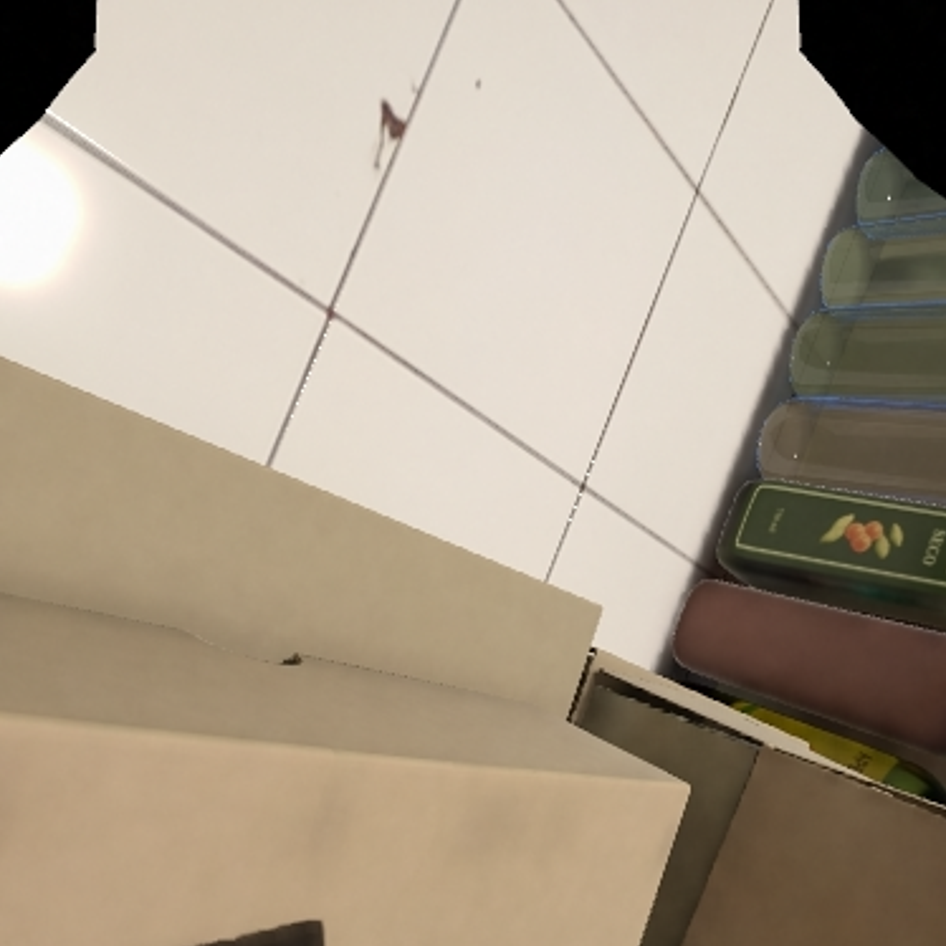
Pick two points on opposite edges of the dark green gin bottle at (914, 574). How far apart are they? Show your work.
Actual size: about 7.6 cm
Endpoints: (906, 619), (929, 503)
Size in pixels = sqrt((929 - 906)^2 + (619 - 503)^2) = 118 px
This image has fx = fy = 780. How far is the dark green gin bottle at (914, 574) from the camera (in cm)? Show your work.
Depth = focal length * actual size / size in pixels = 780 * 7.6 / 118 = 50.2 cm
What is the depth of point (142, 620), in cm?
17.9
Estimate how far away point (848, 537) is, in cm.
52.0
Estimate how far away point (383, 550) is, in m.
0.22
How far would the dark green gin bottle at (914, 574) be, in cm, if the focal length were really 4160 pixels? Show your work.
Depth = focal length * actual size / size in pixels = 4160 * 7.6 / 118 = 267.9 cm
